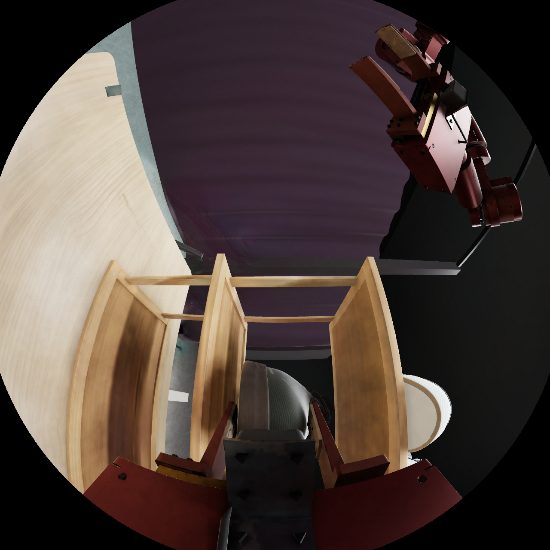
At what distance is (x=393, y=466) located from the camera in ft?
0.33

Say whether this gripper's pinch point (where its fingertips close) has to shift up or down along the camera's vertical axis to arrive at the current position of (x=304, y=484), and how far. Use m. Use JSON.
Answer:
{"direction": "up", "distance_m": 0.039}

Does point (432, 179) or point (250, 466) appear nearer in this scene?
point (250, 466)

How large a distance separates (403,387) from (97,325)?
37.0cm

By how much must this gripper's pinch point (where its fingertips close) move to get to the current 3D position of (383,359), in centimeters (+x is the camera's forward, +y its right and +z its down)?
(5.1, 11.4, -1.6)

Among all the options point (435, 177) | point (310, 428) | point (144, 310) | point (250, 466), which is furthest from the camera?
point (144, 310)

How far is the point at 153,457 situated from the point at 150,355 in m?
0.23

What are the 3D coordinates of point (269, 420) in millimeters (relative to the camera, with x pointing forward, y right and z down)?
(100, -4, 88)

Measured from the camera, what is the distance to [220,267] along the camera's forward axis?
0.22 metres

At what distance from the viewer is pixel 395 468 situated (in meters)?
0.10

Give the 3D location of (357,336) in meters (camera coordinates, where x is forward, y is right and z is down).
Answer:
(0.253, 0.114, 0.085)

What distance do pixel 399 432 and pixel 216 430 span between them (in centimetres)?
15.6

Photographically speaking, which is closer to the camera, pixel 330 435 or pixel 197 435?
pixel 330 435

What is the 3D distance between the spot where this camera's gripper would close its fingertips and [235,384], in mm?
193

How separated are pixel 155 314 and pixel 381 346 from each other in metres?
0.40

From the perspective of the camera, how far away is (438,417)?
94mm

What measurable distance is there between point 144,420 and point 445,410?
0.45 metres

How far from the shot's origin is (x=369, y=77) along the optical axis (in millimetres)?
93

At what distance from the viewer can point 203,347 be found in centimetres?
16.9

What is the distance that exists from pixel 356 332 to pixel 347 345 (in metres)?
0.05

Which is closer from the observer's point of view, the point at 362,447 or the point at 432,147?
the point at 432,147

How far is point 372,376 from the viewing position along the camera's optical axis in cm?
19.3

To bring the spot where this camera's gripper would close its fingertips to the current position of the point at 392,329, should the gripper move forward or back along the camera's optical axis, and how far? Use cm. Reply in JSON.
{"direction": "forward", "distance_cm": 5.2}

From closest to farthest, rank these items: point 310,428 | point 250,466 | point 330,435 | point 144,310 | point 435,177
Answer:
1. point 250,466
2. point 330,435
3. point 310,428
4. point 435,177
5. point 144,310

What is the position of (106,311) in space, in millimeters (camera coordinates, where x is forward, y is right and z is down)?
(220, -249, 54)

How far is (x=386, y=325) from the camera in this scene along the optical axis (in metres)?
0.18

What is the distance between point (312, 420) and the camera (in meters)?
0.11
